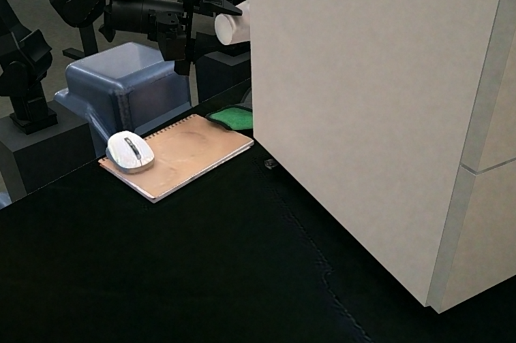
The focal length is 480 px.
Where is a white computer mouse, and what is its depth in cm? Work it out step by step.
Position in the image: (139, 158)
Edges: (116, 165), (143, 139)
Size in the image = √((143 − 116)² + (165 − 139)²) = 37 px
Actual size ≈ 5.7 cm
Distance from the camera = focal length × actual size / size in the image = 480 × 5.7 / 37 = 73.9 cm
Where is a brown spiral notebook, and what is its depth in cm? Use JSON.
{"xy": [176, 143], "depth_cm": 80.4}
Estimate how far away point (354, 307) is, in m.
0.52
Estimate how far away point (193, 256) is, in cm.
59.3
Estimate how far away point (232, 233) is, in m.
0.63
